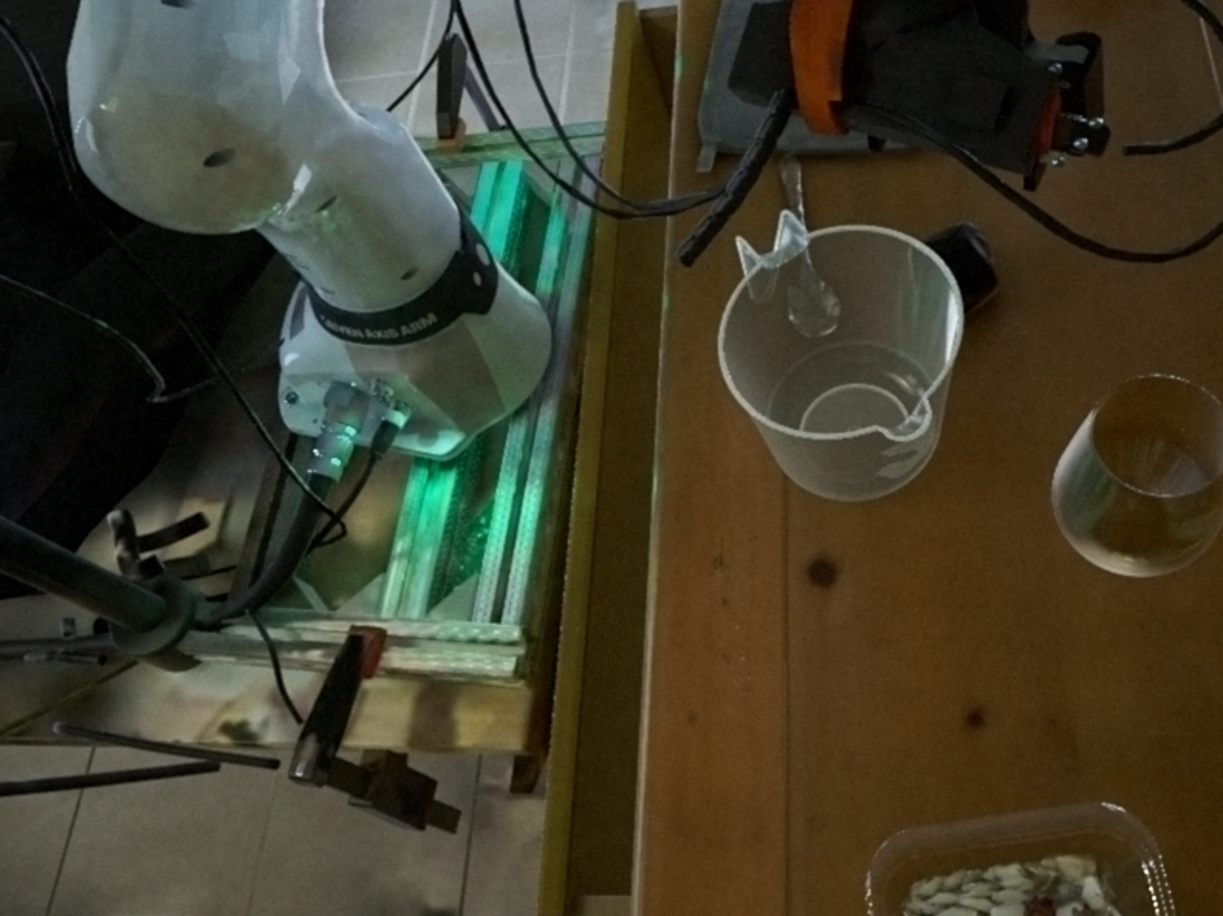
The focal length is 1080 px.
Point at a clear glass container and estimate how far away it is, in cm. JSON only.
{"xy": [1135, 457], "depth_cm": 62.8}
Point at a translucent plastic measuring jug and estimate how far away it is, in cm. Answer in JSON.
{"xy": [821, 395], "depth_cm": 67.5}
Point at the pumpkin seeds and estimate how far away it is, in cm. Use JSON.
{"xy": [1044, 910], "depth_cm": 51.1}
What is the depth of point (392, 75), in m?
2.20
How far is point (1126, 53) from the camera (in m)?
0.79
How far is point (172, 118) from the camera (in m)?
0.48
